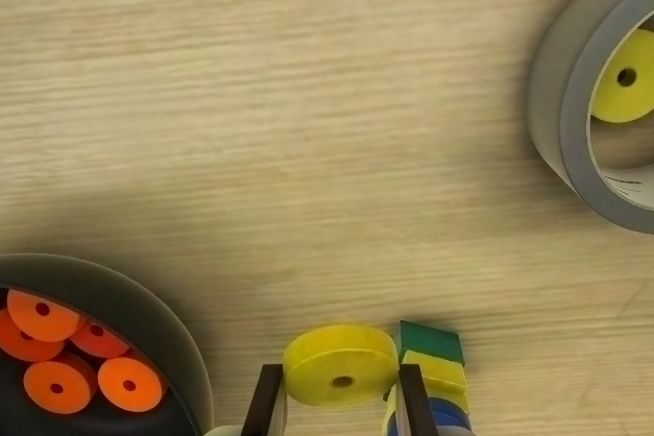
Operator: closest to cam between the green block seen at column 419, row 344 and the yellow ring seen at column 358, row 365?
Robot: the yellow ring
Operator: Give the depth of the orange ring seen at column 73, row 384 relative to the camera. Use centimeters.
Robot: 28.3 centimeters
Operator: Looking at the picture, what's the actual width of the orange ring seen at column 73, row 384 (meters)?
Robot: 0.035 meters
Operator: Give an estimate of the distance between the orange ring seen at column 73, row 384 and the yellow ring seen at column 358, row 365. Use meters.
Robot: 0.202 meters
